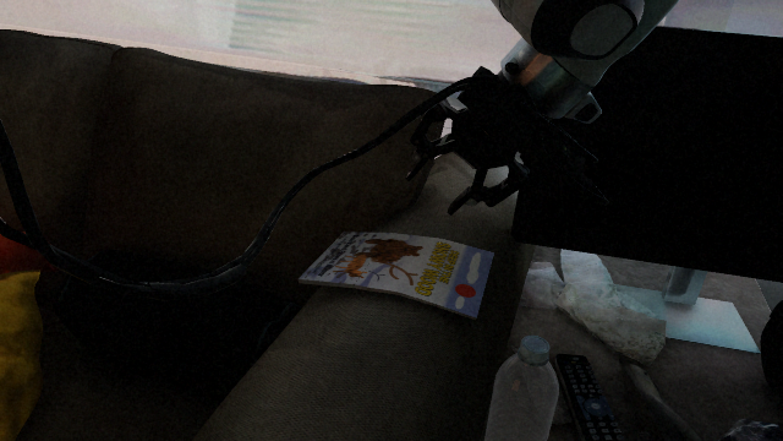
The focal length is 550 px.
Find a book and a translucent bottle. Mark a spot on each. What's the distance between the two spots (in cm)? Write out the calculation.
Book: pixel (376, 270), depth ≈ 70.2 cm
Translucent bottle: pixel (510, 420), depth ≈ 53.8 cm
Offset in the image plane ≈ 19.1 cm
Depth offset = 70.2 - 53.8 = 16.4 cm
Distance = √(offset in the image plane² + depth offset²) = √(19.1² + 16.4²) = 25.2 cm
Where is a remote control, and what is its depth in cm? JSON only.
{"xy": [595, 425], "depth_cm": 65.7}
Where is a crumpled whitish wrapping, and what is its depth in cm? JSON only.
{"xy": [642, 335], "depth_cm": 83.3}
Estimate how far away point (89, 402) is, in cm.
85.5
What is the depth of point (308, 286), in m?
0.961
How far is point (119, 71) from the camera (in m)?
1.081
